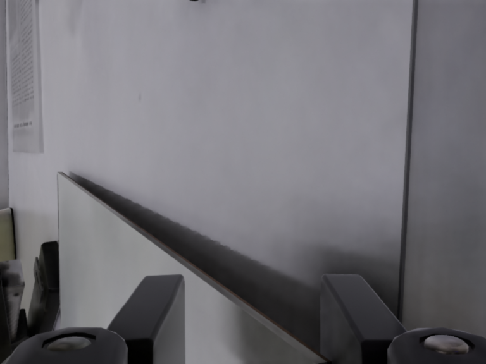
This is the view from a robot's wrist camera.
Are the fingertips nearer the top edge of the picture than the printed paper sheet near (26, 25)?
No.
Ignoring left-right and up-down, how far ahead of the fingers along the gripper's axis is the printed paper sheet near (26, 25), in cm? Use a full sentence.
Along where the gripper points, the separation between its tips and the printed paper sheet near (26, 25) is 37.4 centimeters.
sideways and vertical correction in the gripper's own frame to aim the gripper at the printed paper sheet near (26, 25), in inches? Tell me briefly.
The gripper should go 7.0 inches left and 4.9 inches up.
